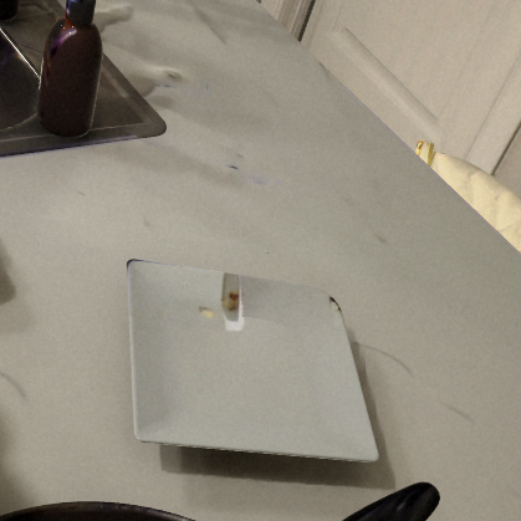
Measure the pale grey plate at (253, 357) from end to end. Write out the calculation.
Physical span ≈ 19.3 cm
Edge pixels: (130, 350), (356, 370)
Apparent span = √((356 - 130)² + (370 - 350)²) = 227 px
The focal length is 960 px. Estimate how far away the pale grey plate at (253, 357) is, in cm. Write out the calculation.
Depth = focal length × physical span / apparent span = 960 × 19.3 / 227 = 81.6 cm
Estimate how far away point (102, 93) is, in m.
1.075
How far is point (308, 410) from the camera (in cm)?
78.4
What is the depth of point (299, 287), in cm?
87.2
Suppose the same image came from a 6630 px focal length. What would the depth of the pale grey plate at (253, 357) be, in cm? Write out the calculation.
Depth = focal length × physical span / apparent span = 6630 × 19.3 / 227 = 563.7 cm
